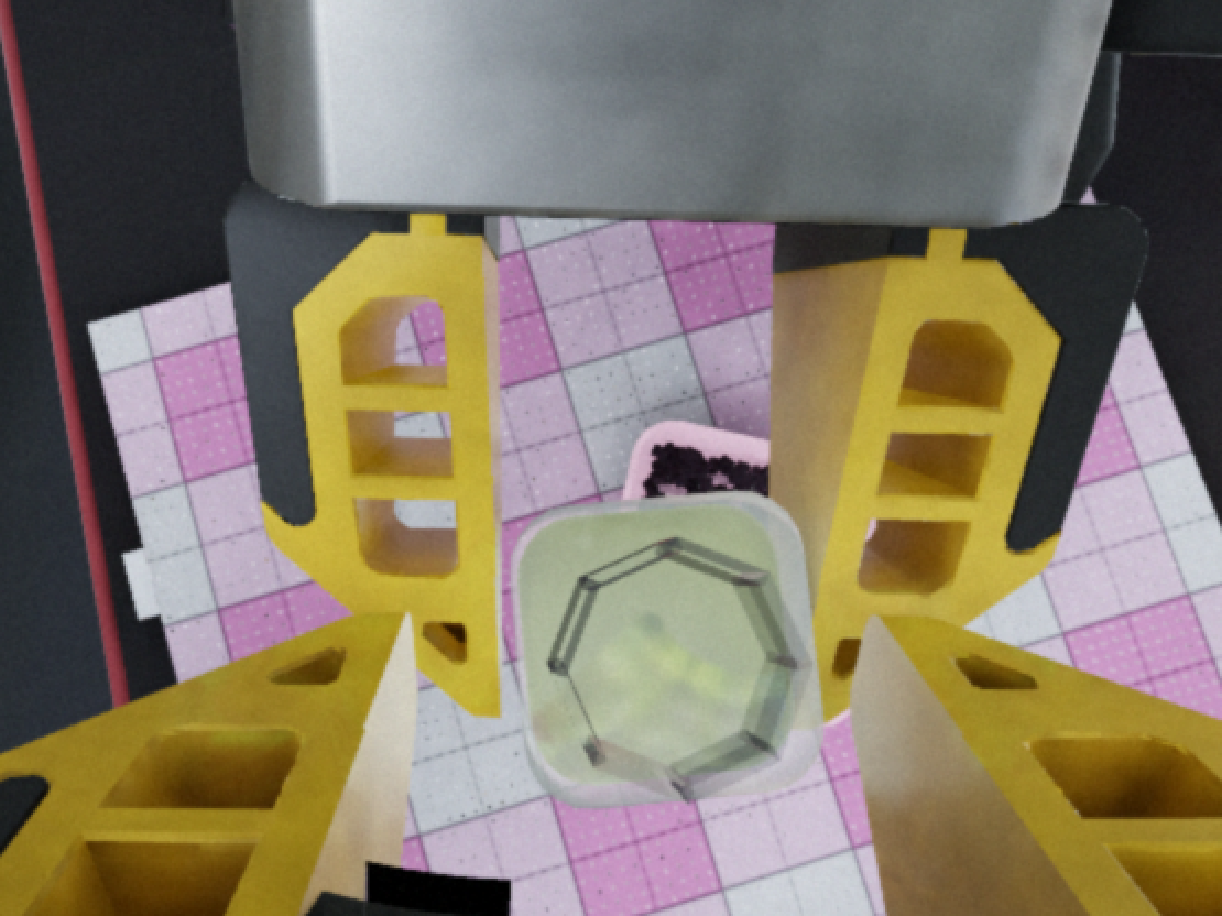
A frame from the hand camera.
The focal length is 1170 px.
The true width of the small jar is 3 centimetres.
